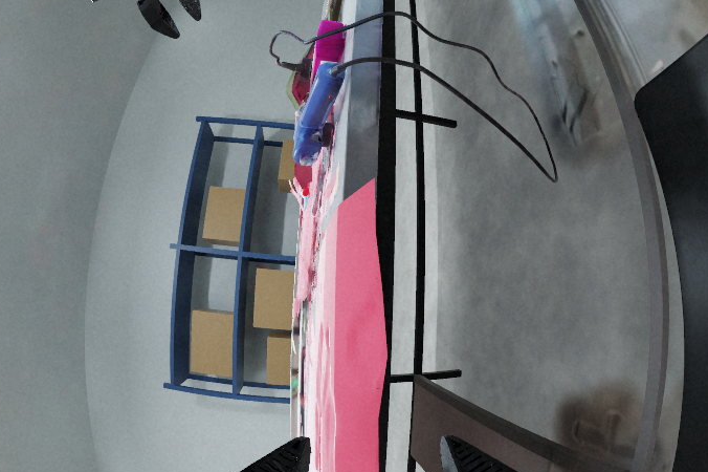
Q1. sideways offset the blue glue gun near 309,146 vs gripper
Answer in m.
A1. 0.062 metres to the left.

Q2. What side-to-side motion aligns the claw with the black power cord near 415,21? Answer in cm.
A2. 4.1 centimetres to the right.

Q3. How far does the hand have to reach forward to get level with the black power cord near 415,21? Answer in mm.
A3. About 227 millimetres.

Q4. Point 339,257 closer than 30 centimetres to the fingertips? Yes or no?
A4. Yes.

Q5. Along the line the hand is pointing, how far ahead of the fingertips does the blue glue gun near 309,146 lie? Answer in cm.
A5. About 24.3 centimetres.

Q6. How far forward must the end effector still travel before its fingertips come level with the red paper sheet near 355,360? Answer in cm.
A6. About 5.6 centimetres.

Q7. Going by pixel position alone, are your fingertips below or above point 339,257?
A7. Below.

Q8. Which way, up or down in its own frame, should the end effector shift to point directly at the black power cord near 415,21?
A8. Up.

